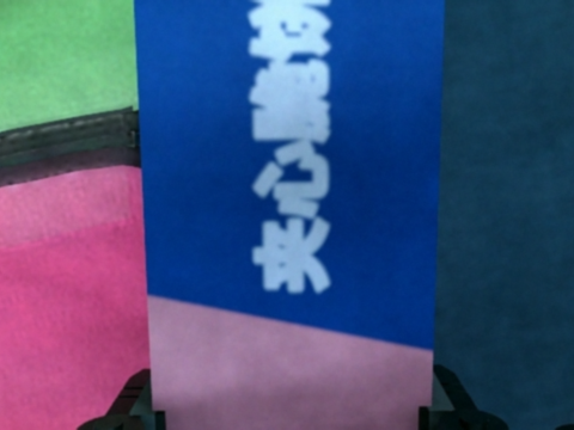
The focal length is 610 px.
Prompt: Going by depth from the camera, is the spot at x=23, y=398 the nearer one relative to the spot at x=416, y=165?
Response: nope

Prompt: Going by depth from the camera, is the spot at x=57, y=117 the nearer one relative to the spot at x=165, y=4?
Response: nope

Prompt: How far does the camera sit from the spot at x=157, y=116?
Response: about 4.3 inches

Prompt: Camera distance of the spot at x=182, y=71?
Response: about 4.2 inches

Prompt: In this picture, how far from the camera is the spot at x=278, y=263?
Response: about 4.4 inches

